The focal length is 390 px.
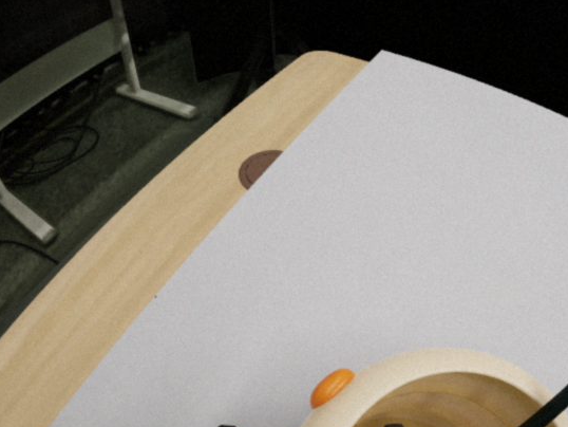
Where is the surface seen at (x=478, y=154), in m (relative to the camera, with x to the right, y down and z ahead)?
(0.175, -0.053, 0.321)

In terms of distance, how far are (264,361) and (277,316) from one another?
3.0cm

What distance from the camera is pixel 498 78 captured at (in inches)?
56.80

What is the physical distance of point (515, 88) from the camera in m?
1.440

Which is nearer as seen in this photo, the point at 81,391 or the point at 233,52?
the point at 81,391

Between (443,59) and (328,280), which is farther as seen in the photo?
(443,59)

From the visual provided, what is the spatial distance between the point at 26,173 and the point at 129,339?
145.7 centimetres

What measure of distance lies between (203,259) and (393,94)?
0.262 m

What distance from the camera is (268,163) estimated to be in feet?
1.128

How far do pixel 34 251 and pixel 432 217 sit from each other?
120.6 centimetres

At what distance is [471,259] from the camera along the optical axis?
248 millimetres

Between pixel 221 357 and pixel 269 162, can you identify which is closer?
pixel 221 357

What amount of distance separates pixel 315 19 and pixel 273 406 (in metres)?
1.772

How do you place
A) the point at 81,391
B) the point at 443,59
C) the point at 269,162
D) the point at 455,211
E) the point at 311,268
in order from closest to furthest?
1. the point at 81,391
2. the point at 311,268
3. the point at 455,211
4. the point at 269,162
5. the point at 443,59

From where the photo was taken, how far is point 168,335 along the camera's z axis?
0.719 feet

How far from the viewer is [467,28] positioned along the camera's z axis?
1348mm

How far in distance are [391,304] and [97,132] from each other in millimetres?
1530

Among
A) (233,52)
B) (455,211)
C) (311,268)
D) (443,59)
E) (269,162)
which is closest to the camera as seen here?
(311,268)

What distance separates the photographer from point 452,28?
1.371 m

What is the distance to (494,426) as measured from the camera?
0.454 ft

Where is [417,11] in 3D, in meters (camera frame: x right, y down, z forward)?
(0.531, -0.819, 1.377)

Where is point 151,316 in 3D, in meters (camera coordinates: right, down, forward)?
(-0.082, 0.063, 0.228)

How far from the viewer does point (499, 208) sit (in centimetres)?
27.8
